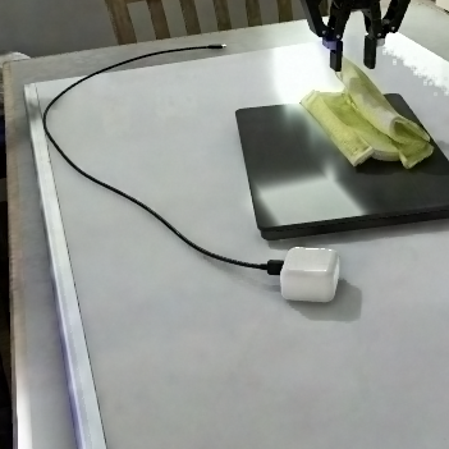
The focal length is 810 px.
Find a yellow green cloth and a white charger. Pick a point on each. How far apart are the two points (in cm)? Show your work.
Yellow green cloth: pixel (376, 137), depth ≈ 91.3 cm
White charger: pixel (302, 271), depth ≈ 67.3 cm
Offset in the image plane ≈ 12.9 cm
Depth offset = 91.3 − 67.3 = 24.0 cm
Straight-line distance = √(offset in the image plane² + depth offset²) = √(12.9² + 24.0²) = 27.2 cm
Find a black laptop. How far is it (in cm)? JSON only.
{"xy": [278, 160], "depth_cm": 89.7}
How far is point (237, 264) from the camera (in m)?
0.717
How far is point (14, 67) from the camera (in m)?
1.291
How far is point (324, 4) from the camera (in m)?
1.596
